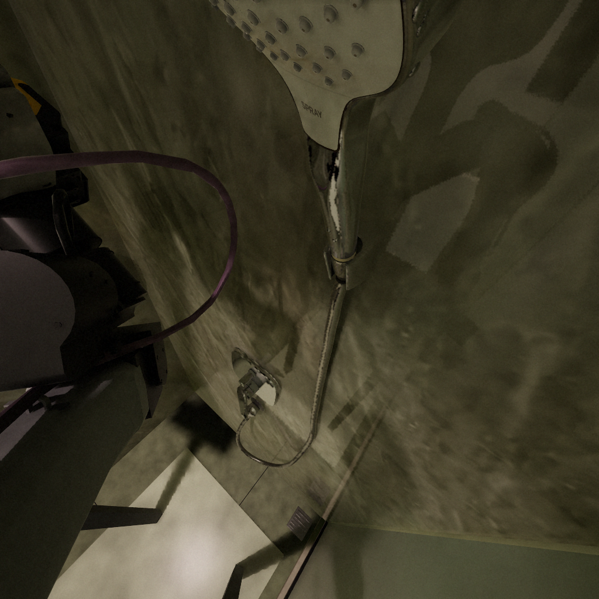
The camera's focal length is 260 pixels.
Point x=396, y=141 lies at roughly 18.7 cm from the camera.
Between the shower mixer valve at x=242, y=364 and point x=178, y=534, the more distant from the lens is point x=178, y=534.
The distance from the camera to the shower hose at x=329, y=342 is 34.7 cm.
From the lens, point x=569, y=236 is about 15.9 cm away.
